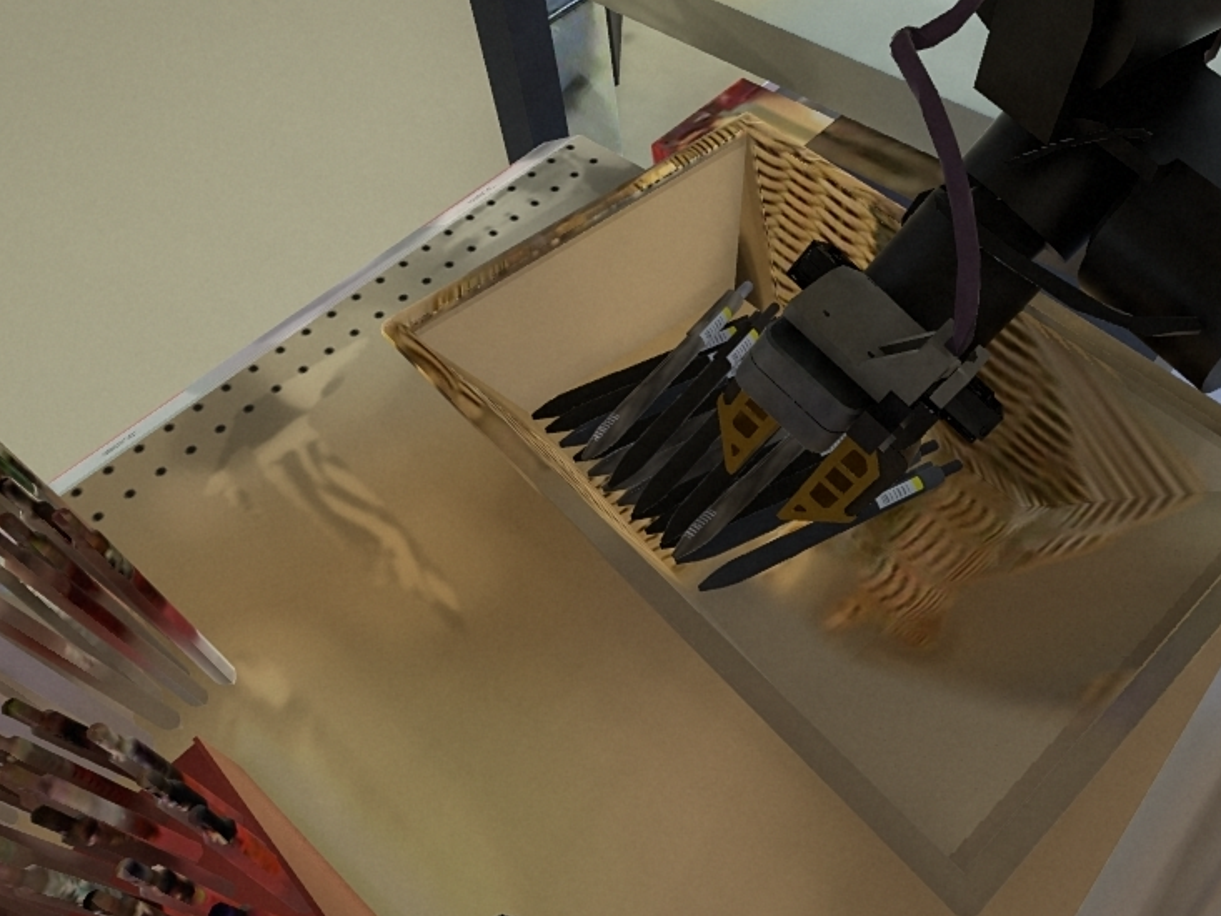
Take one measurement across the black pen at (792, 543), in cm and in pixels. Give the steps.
Actual size ≈ 14.3 cm
Opposite edges: (699, 590), (959, 460)
Size in the image = sqrt((959 - 699)^2 + (590 - 460)^2) = 291 px
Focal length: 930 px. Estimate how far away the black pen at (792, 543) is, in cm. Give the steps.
Depth = focal length * actual size / size in the image = 930 * 14.3 / 291 = 45.7 cm
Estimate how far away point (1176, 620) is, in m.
0.330
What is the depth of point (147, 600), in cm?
33.3
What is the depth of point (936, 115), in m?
0.248
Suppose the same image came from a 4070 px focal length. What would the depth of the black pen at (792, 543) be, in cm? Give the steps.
Depth = focal length * actual size / size in the image = 4070 * 14.3 / 291 = 200.0 cm
